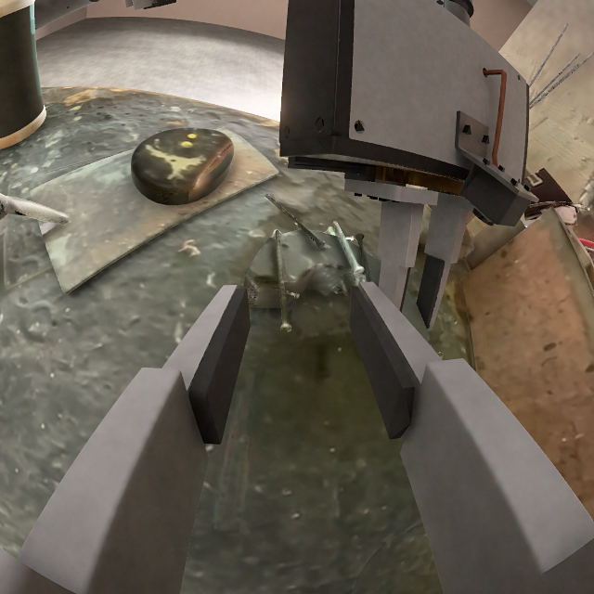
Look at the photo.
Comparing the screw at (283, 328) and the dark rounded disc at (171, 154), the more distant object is the dark rounded disc.
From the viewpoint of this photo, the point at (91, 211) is 14.8 centimeters away.
